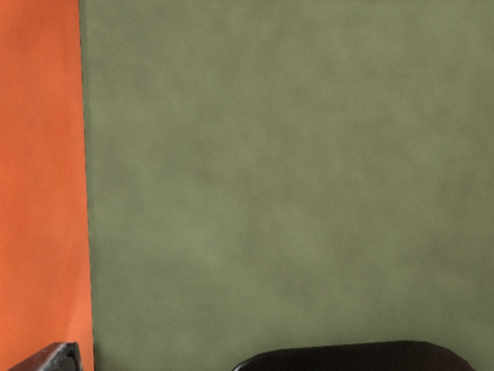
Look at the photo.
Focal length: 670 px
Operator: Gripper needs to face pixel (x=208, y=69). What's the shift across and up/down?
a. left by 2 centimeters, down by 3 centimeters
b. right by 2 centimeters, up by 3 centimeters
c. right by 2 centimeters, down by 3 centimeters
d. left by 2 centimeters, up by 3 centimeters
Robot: d.
